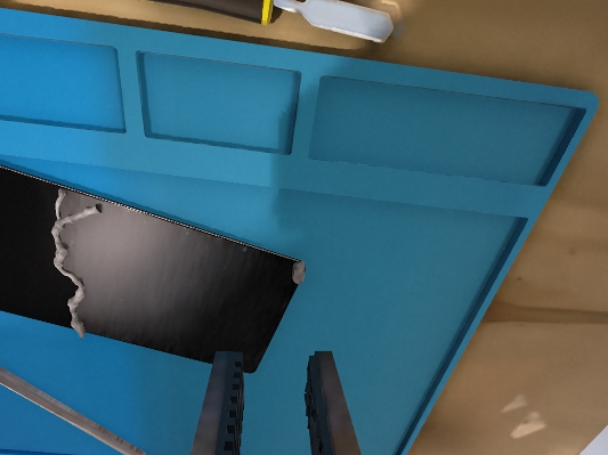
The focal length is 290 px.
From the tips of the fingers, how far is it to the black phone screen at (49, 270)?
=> 11.2 centimetres
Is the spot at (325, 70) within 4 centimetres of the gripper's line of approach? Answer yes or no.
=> no
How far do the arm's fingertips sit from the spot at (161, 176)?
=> 8.8 centimetres
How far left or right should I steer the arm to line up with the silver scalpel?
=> 14.6 centimetres left
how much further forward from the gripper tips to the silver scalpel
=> 4.3 centimetres
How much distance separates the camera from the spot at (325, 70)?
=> 9.7 centimetres
